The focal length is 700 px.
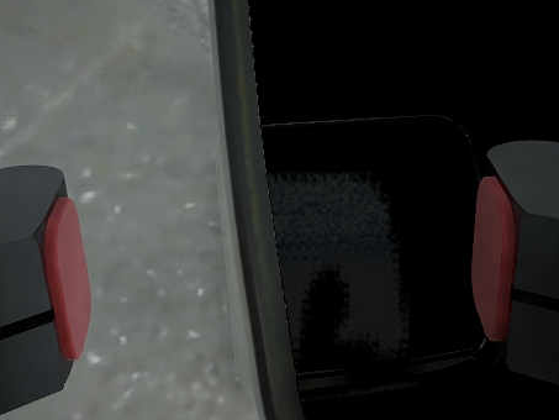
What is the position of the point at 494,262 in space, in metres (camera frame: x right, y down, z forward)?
(0.047, 0.011, 0.153)

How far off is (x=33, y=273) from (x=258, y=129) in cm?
7.1

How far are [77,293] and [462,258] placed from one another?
1.039 feet

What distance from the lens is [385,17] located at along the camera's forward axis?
0.32 meters

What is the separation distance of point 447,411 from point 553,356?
0.21m

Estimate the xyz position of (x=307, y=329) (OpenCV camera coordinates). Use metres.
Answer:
(0.017, 0.070, 0.408)

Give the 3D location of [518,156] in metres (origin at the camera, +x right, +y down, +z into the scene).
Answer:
(0.058, -0.013, 0.170)

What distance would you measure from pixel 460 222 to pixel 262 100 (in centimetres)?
14.8

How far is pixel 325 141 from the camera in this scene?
1.423 feet

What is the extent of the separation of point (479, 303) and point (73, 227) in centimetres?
9.9

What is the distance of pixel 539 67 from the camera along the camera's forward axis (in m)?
0.38

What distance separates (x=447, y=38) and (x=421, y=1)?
45mm

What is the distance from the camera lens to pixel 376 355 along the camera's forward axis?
1.354ft

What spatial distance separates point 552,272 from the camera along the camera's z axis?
0.14 m

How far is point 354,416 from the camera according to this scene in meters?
0.35

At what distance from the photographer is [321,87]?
393 mm

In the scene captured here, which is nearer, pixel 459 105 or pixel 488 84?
pixel 488 84

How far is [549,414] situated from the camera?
309 millimetres

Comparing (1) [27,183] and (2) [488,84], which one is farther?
(2) [488,84]

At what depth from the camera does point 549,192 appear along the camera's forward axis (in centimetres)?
14.8

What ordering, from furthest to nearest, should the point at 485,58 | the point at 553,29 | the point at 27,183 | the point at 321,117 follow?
the point at 321,117
the point at 485,58
the point at 553,29
the point at 27,183

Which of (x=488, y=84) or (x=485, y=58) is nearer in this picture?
(x=485, y=58)

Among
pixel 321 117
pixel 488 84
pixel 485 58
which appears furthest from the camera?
pixel 321 117
